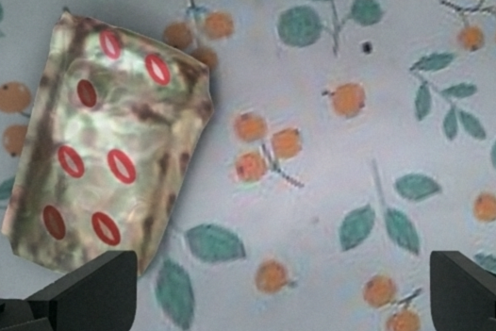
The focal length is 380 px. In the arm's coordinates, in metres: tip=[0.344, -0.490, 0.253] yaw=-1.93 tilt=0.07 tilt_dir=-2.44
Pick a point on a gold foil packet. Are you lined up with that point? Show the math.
Gold foil packet: pixel (136, 149)
Spot straight below the gripper: (279, 189)
Offset right in the picture: about -0.089 m
Offset up in the picture: about 0.032 m
Picture right, in the arm's axes = (cos(yaw), sin(yaw)) = (cos(-1.93), sin(-1.93)) = (-0.352, -0.936)
Picture up, in the arm's axes = (-sin(yaw), cos(yaw)) = (0.936, -0.352)
Move = offset right * picture right + offset up * picture up = -0.089 * (-0.352, -0.936) + 0.032 * (0.936, -0.352) = (0.061, 0.072) m
Target = tip + move = (0.344, -0.490) + (0.061, 0.072) = (0.405, -0.418) m
Distance to move = sqrt(0.061^2 + 0.072^2) = 0.094 m
Lined up (within 0.02 m)? 0.094 >= 0.02, so no
